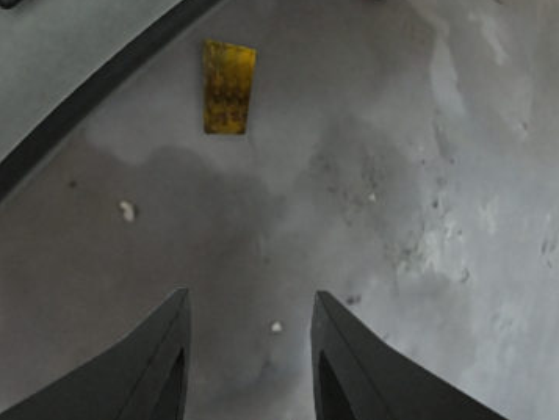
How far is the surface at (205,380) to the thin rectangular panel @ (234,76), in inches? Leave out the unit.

11

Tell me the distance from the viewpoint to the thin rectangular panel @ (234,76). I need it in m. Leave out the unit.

0.40

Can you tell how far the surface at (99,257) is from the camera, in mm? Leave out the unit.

358

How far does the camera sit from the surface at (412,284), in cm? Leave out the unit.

49

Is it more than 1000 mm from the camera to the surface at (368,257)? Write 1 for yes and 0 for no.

0

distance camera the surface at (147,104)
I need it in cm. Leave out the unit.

38

